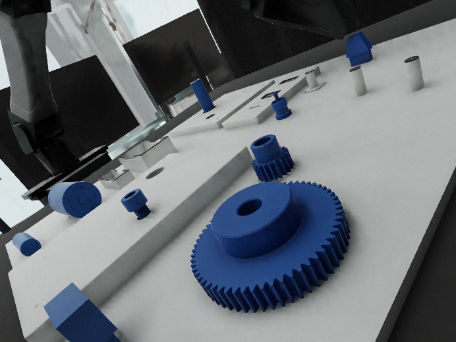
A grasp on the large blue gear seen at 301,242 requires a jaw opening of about two inches.
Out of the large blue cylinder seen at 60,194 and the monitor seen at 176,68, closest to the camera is the large blue cylinder.
